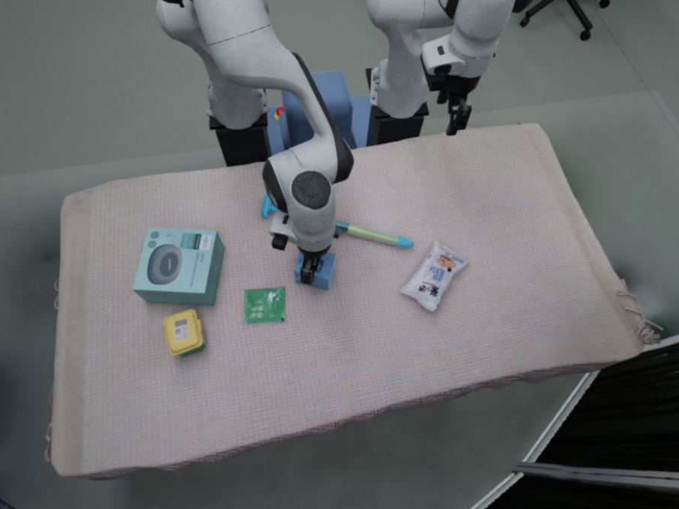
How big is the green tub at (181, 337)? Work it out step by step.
Actual span ≈ 10.1 cm
Opposite edges: (178, 312), (190, 354)
Apparent span = sqrt((190 - 178)^2 + (354 - 312)^2) = 44 px
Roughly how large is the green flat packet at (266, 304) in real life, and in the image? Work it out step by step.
Actual span ≈ 10.1 cm
Opposite edges: (244, 306), (285, 304)
Apparent span = sqrt((285 - 244)^2 + (306 - 304)^2) = 41 px
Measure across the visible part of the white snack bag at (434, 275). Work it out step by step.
Actual span ≈ 9.0 cm
Opposite edges: (419, 265), (448, 285)
Apparent span = sqrt((448 - 419)^2 + (285 - 265)^2) = 35 px
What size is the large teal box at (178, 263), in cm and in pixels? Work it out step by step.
Actual span ≈ 18.3 cm
Opposite edges: (176, 304), (180, 228)
Apparent span = sqrt((180 - 176)^2 + (304 - 228)^2) = 76 px
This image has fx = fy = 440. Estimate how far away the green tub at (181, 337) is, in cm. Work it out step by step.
Depth = focal length * actual span / apparent span = 440 * 10.1 / 44 = 101.0 cm
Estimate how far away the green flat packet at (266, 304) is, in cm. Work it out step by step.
Depth = focal length * actual span / apparent span = 440 * 10.1 / 41 = 108.4 cm
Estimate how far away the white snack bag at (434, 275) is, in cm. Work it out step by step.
Depth = focal length * actual span / apparent span = 440 * 9.0 / 35 = 113.1 cm
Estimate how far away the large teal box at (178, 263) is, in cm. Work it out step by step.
Depth = focal length * actual span / apparent span = 440 * 18.3 / 76 = 105.9 cm
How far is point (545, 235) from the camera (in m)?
1.23
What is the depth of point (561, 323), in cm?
112.4
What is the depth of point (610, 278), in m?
1.19
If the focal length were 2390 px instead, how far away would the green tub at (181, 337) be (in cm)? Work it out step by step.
Depth = focal length * actual span / apparent span = 2390 * 10.1 / 44 = 548.6 cm
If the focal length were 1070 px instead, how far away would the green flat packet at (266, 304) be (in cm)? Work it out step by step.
Depth = focal length * actual span / apparent span = 1070 * 10.1 / 41 = 263.6 cm
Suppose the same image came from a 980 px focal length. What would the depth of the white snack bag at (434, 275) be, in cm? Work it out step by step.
Depth = focal length * actual span / apparent span = 980 * 9.0 / 35 = 252.0 cm
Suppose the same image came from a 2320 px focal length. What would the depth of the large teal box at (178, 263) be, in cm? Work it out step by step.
Depth = focal length * actual span / apparent span = 2320 * 18.3 / 76 = 558.6 cm
